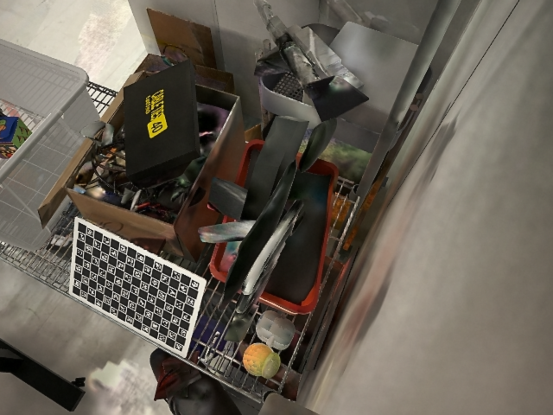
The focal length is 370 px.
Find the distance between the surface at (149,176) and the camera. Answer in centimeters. 63.1 cm
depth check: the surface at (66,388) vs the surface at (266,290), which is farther the surface at (66,388)
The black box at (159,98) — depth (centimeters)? 69.6 cm
